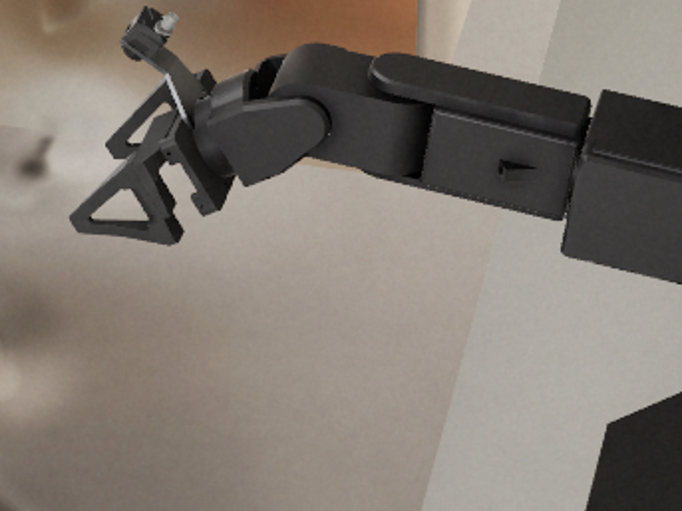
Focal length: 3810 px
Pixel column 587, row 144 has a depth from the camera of 8 feet.
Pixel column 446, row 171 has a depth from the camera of 8 feet.
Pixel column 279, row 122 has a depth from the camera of 8 feet.
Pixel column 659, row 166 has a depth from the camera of 8 feet.
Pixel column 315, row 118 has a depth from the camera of 8 feet.
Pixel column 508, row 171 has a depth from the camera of 8 feet.
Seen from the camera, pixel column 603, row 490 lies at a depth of 11 feet.
